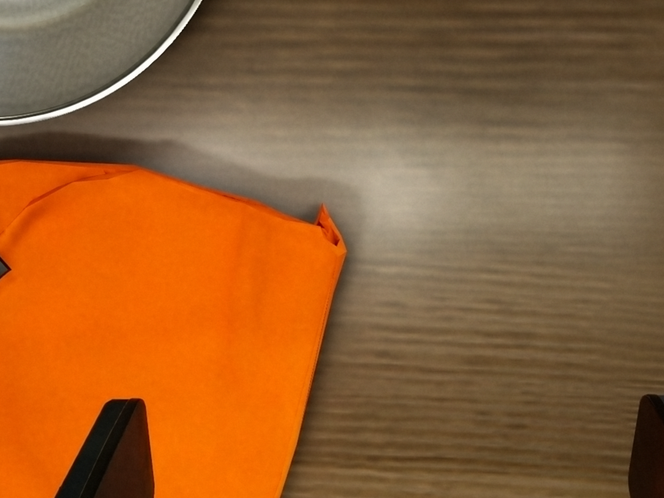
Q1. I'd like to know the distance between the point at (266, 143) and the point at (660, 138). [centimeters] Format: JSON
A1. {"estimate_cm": 11.1}

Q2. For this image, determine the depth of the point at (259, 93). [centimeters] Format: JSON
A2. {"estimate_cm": 19.7}

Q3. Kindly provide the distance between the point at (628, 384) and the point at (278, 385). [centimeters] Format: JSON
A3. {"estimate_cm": 11.3}

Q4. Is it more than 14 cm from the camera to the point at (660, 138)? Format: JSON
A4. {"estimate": true}

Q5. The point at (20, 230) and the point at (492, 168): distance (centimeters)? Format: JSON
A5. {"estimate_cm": 13.1}

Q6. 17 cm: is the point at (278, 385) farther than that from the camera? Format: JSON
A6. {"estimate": true}

